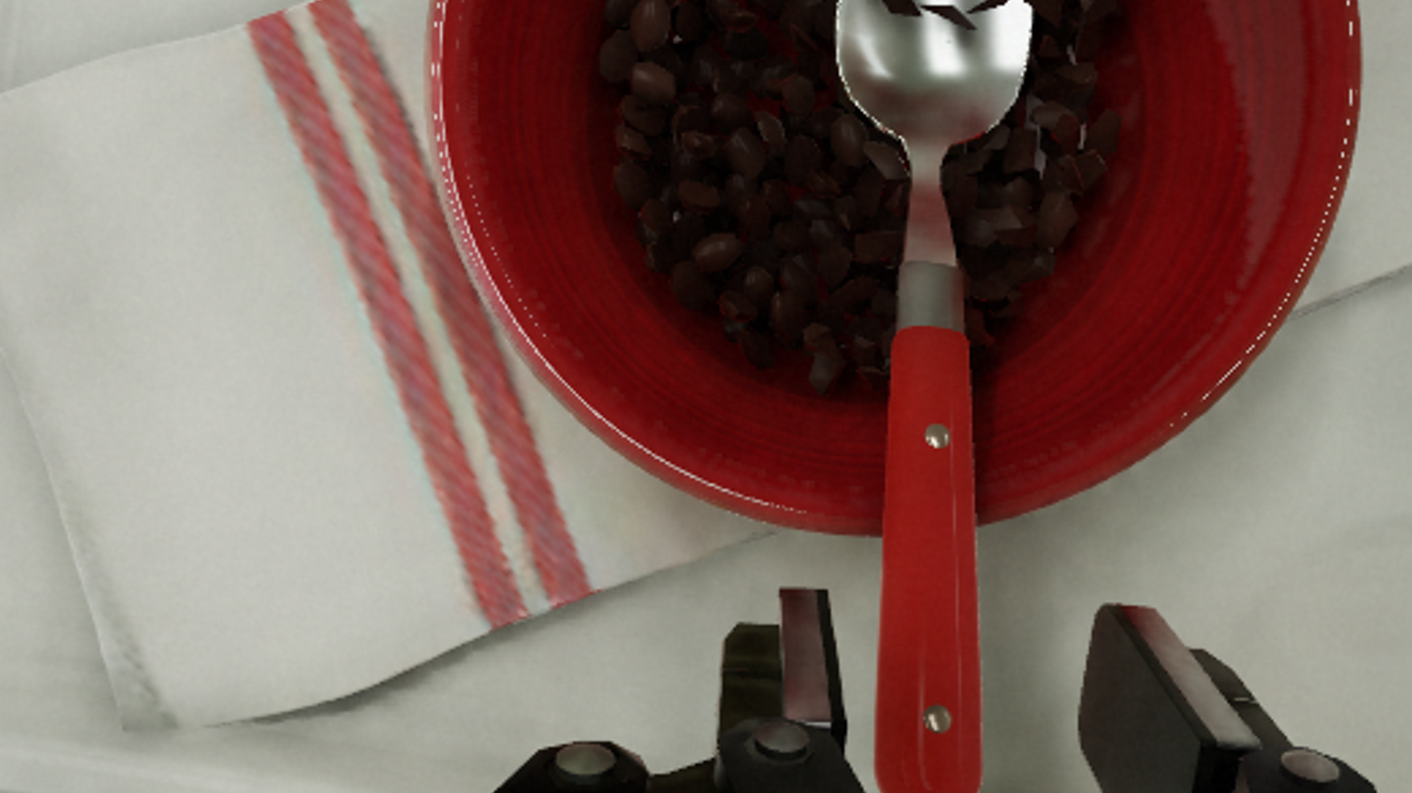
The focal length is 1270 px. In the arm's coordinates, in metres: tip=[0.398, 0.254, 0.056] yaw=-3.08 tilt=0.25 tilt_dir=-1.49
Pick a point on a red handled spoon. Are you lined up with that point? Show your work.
Red handled spoon: at (927, 593)
Spot straight below the gripper: (909, 612)
Error right in the image ≈ 0.003 m
Error up in the image ≈ 0.004 m
Image right, in the arm's axes = (cos(yaw), sin(yaw)) = (cos(-3.08), sin(-3.08)) = (-0.998, -0.062)
Image up, in the arm's axes = (-sin(yaw), cos(yaw)) = (0.062, -0.998)
Move = error right × image right + error up × image up = 0.003 × (-0.998, -0.062) + 0.004 × (0.062, -0.998) = (-0.003, -0.004) m
Goal = tip + move = (0.398, 0.254) + (-0.003, -0.004) = (0.395, 0.250) m
Distance to move = √((-0.003)² + (-0.004)²) = 0.005 m
Lined up (within 0.02 m)? 0.005 < 0.02, so yes
